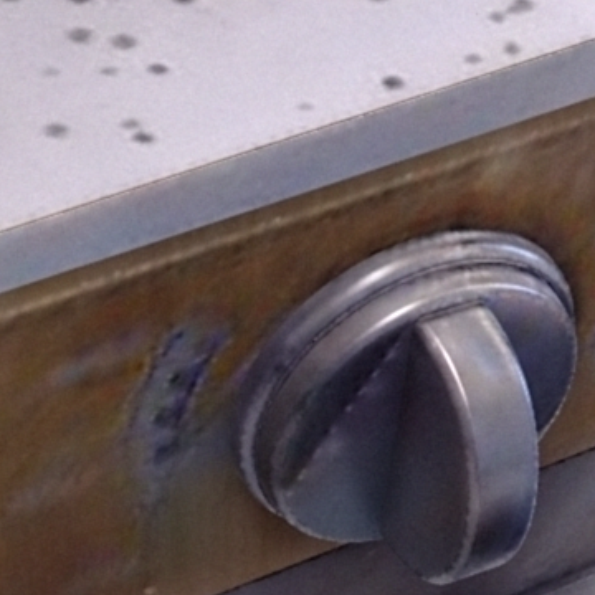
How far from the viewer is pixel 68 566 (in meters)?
0.344

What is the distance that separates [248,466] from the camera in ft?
1.119

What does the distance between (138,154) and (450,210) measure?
5.3 cm

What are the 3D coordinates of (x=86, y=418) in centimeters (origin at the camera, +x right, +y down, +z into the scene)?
(-2.8, 1.6, 32.4)

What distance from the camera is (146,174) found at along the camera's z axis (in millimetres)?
295

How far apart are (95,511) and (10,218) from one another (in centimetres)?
6.4

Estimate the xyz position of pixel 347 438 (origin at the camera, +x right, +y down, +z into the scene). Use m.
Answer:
(0.007, 0.020, 0.337)

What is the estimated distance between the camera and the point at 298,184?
306mm

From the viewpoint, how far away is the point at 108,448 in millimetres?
331

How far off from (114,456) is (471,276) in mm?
55

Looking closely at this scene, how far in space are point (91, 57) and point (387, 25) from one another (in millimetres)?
39

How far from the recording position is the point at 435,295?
1.071ft

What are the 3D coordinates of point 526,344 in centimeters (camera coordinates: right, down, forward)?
(3.3, 0.7, 34.2)

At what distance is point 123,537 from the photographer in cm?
34.6

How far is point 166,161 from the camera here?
296mm

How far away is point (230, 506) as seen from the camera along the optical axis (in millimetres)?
352

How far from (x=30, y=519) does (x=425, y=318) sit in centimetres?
6.1
